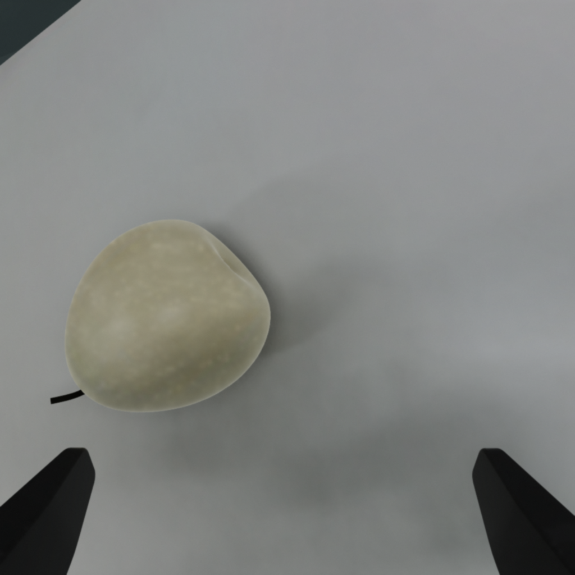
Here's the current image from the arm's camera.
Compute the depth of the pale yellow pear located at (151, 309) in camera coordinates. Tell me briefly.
About 13.8 cm from the camera.

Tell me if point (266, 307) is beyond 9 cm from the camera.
yes

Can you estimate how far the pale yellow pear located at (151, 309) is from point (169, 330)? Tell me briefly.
About 0.9 cm apart.

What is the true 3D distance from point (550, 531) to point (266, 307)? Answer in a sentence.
It's about 11.6 cm.

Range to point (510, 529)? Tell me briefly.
Approximately 7.9 cm.

